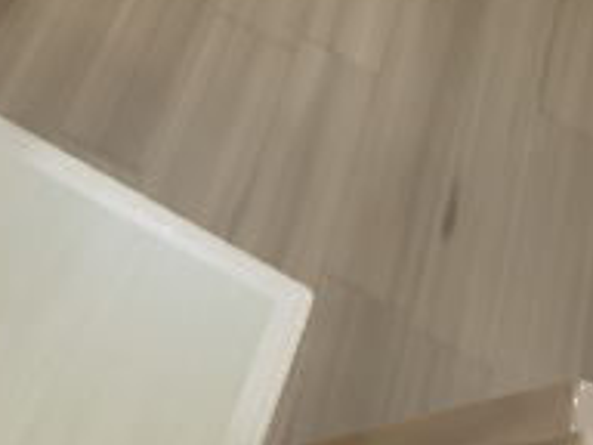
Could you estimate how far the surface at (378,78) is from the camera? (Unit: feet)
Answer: Approximately 6.2 feet
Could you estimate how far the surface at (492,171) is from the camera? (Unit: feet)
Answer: Approximately 6.3 feet
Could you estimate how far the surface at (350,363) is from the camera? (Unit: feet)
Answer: Approximately 5.4 feet
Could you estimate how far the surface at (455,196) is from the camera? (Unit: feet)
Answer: Approximately 6.1 feet
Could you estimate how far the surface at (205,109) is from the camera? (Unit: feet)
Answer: Approximately 5.6 feet
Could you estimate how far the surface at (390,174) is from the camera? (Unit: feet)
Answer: Approximately 5.9 feet
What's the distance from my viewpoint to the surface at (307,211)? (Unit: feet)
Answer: Approximately 5.6 feet
